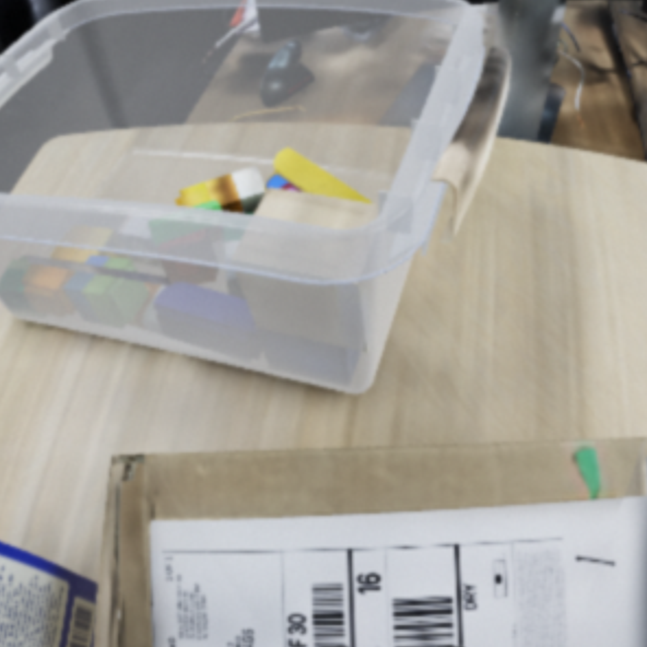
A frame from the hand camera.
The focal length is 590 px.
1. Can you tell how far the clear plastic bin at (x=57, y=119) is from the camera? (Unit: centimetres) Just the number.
41.9
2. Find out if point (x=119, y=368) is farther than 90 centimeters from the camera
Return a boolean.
false
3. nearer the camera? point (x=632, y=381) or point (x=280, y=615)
point (x=280, y=615)
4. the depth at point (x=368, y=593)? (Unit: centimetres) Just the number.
19.0
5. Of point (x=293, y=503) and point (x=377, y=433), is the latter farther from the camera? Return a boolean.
true
